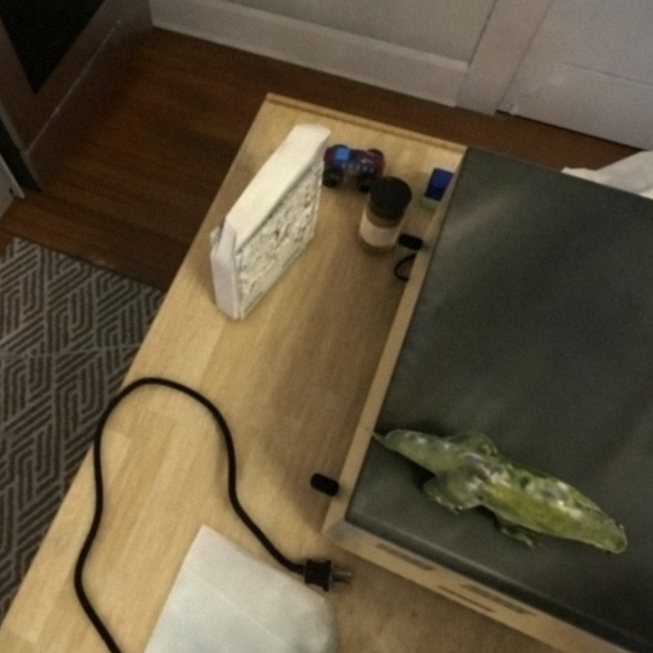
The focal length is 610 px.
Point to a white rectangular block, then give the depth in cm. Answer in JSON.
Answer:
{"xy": [270, 258], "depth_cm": 66.8}

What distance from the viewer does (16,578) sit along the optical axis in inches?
53.69

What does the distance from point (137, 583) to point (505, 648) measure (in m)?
0.347

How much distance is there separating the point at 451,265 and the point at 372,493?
0.200 meters

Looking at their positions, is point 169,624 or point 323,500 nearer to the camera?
point 169,624

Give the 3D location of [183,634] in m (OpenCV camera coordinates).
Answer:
(-0.140, 0.289, 0.589)

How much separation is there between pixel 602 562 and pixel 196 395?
395 millimetres

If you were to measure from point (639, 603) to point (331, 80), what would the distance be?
188.1 cm

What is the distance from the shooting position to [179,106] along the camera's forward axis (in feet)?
6.321

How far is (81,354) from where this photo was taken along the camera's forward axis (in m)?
1.572

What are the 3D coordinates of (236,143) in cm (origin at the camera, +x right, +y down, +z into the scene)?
(-29.6, -59.1, 189.2)

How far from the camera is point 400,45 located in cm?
189.7

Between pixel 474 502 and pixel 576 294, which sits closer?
pixel 474 502

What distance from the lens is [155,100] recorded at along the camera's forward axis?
1.926m

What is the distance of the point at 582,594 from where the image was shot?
44.9 cm

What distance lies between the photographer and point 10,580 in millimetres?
1361

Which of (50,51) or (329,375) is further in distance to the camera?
(50,51)

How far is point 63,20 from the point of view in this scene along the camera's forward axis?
1462 mm
